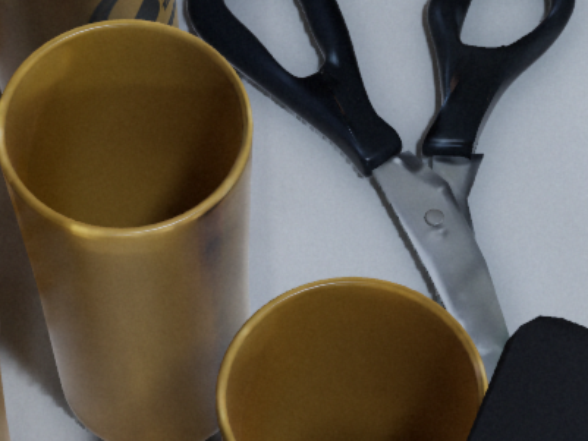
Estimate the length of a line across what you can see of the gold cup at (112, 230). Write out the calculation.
Physical size ≈ 6.0 cm
Edges: (20, 230), (248, 230)
Apparent size = 248 − 20 = 228 px
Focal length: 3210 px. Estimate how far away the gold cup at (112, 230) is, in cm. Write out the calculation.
Depth = focal length × physical size / apparent size = 3210 × 6.0 / 228 = 84.5 cm
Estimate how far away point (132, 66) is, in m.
0.848
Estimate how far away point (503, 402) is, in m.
0.672
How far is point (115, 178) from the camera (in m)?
0.890
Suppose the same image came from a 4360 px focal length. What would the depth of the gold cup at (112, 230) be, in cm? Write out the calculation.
Depth = focal length × physical size / apparent size = 4360 × 6.0 / 228 = 114.7 cm
